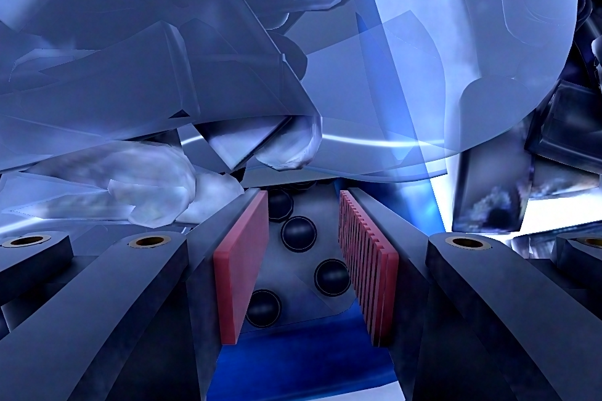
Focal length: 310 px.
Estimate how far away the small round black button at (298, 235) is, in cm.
14.6
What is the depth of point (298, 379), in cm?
10.1
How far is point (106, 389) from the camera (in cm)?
2.4
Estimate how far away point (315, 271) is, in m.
0.13
